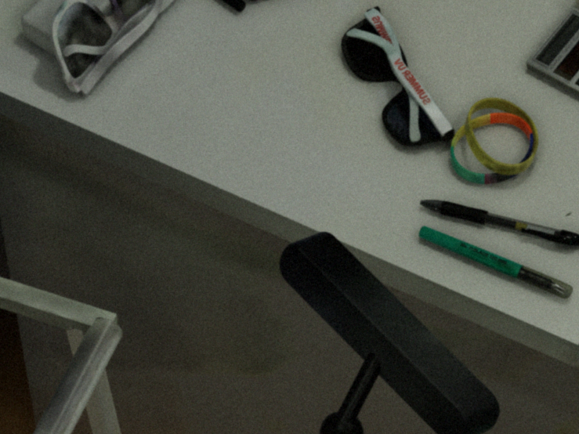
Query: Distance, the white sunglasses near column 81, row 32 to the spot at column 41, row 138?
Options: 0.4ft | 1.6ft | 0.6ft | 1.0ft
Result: 0.6ft
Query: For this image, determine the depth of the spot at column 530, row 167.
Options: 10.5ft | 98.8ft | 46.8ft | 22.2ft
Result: 10.5ft
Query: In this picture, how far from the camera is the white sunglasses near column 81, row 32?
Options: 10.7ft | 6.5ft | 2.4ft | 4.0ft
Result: 10.7ft
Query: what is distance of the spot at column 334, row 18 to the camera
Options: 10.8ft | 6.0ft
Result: 10.8ft
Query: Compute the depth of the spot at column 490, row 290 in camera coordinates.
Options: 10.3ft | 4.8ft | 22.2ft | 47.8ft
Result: 10.3ft
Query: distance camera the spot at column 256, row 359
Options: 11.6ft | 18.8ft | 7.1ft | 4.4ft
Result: 11.6ft
